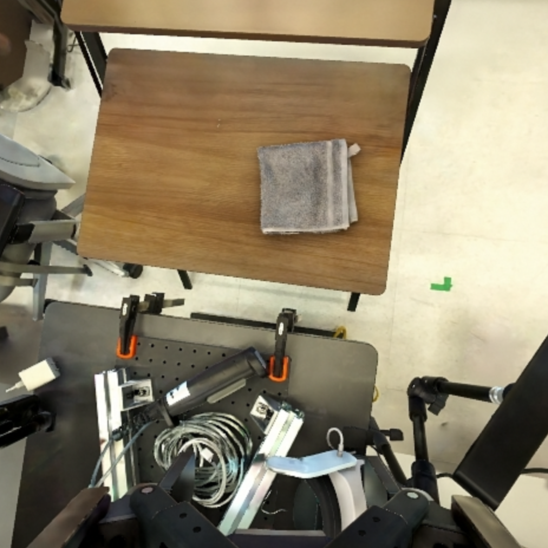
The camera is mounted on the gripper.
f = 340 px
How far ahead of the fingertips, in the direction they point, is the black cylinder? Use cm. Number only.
35.1

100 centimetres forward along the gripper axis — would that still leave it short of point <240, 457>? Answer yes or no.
no

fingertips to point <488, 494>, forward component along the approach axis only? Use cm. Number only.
6.7

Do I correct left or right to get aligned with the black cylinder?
left

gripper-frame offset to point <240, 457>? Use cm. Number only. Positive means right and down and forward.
[-6.7, 16.3, 39.9]

